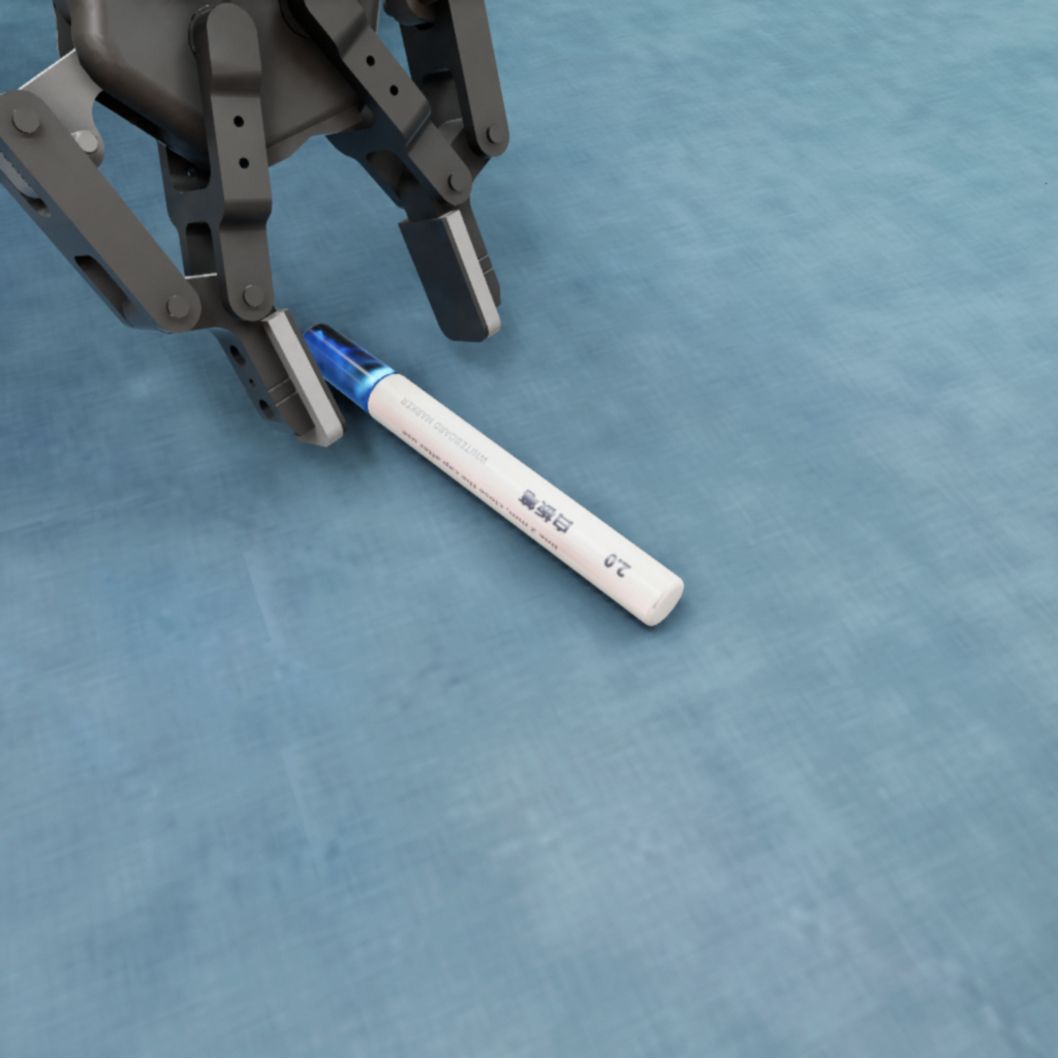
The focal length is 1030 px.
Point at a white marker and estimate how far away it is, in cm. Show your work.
Location: (426, 421)
Opposite edges: (507, 519), (540, 476)
Size in the image = √((540 - 507)² + (519 - 476)²) = 54 px
Real size ≈ 1.5 cm
Distance = focal length × real size / size in the image = 1030 × 1.5 / 54 = 28.6 cm
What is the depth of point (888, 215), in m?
0.384
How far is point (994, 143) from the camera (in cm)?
41.7
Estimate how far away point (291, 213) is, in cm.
37.6
